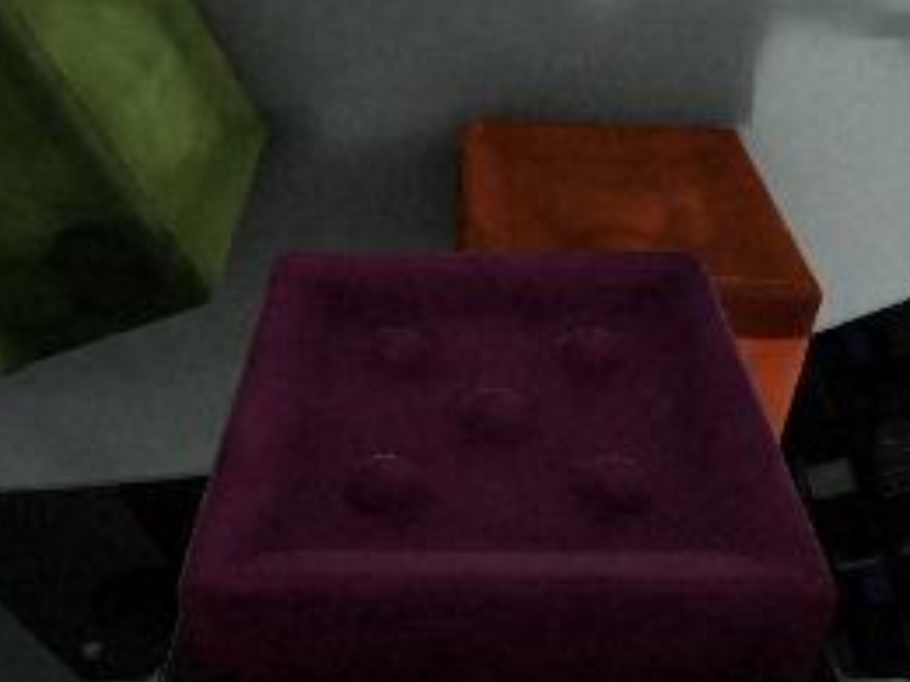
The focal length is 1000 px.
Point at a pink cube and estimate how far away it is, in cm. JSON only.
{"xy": [579, 501], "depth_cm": 9.3}
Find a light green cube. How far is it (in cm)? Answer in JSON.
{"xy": [57, 134], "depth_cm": 13.3}
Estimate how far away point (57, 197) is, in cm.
14.0
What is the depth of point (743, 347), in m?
0.157
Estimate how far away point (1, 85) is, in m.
0.131
